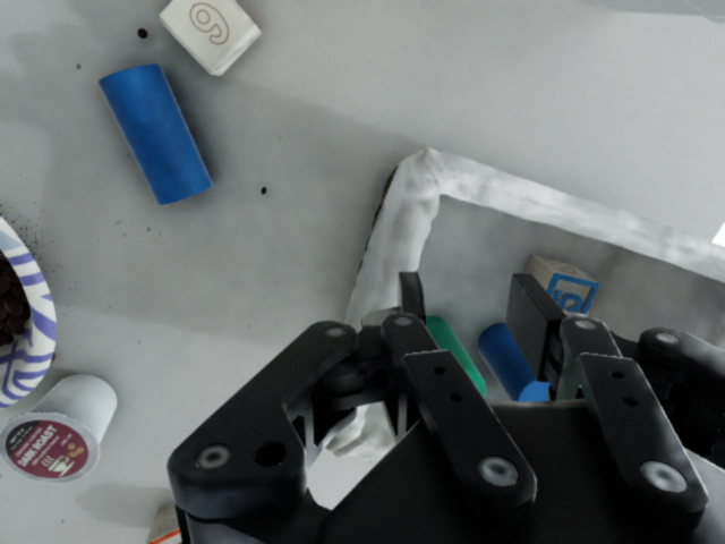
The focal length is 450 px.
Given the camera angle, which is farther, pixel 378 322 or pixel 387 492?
pixel 378 322

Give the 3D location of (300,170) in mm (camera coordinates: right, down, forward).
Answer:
(-34, -56, 250)

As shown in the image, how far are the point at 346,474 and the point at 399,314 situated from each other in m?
0.249

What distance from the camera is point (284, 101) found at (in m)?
0.236

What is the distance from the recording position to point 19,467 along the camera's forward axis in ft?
0.813

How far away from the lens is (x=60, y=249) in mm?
251

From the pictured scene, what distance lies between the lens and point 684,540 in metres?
0.067

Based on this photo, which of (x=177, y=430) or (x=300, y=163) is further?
(x=177, y=430)

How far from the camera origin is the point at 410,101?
0.242m

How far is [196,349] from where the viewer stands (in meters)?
0.283

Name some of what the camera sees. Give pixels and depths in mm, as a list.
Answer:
- coffee pod (62, 421): 240 mm
- blue cylinder (168, 160): 213 mm
- small block (225, 23): 194 mm

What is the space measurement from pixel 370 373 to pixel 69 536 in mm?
341

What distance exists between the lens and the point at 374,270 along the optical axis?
0.655ft

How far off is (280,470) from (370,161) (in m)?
0.201

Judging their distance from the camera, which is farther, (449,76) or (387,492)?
(449,76)

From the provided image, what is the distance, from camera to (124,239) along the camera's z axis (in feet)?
0.830

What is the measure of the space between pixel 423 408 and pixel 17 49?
0.830 feet

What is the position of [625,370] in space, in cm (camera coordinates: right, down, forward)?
(5.6, 2.1, 9.6)
